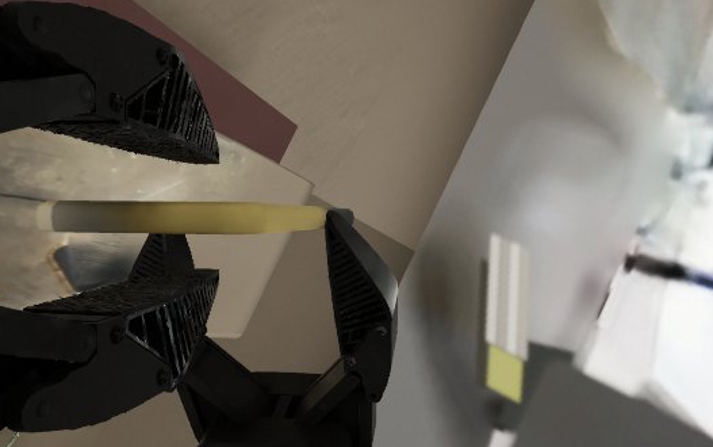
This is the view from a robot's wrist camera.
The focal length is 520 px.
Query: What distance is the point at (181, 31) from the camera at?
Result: 1.344 m
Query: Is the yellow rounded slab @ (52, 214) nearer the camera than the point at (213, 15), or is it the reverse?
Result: The yellow rounded slab @ (52, 214)
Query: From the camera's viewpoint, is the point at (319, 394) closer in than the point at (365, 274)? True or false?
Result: False
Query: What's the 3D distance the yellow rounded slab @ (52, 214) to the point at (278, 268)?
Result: 1.946 m
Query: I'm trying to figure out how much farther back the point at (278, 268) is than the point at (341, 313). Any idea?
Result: 1.848 m
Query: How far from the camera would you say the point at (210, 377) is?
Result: 0.279 m
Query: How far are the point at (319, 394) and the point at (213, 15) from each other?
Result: 1.335 m
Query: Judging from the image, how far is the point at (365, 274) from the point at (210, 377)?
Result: 0.110 m
